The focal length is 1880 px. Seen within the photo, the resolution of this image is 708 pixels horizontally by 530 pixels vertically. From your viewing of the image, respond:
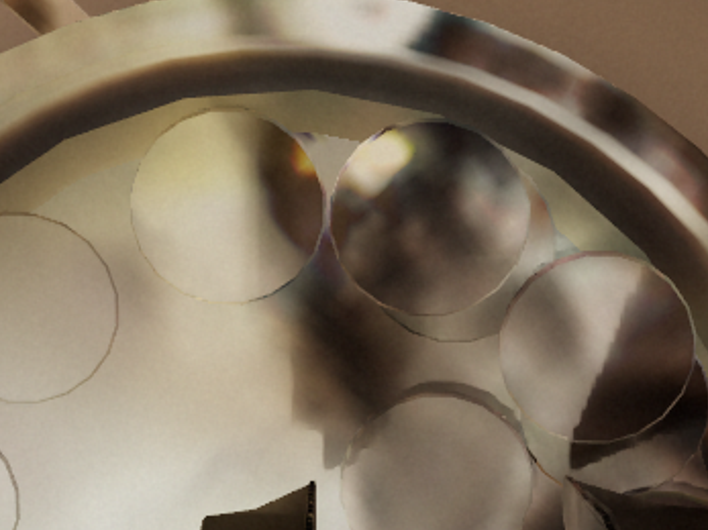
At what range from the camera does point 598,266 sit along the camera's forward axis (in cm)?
23.4

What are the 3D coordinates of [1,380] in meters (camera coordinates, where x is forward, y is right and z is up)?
(0.238, -0.045, -0.015)

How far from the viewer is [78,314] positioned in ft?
0.78

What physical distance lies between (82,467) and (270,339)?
3.0 centimetres

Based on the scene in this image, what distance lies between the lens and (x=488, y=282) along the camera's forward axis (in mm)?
234

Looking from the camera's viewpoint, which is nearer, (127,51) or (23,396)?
(127,51)

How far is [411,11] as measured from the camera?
0.22 metres

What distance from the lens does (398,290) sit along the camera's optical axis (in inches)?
9.21

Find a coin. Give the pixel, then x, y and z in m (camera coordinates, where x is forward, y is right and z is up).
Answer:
[437, 484], at (0.239, 0.011, -0.028)

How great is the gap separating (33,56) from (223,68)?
0.081 feet

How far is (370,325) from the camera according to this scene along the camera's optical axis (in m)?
0.24

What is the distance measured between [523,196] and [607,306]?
0.02m

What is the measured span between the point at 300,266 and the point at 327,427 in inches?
0.85

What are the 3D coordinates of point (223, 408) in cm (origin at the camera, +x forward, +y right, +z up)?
(24.0, -1.7, -1.8)

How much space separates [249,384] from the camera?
239 millimetres

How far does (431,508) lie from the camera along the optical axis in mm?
240
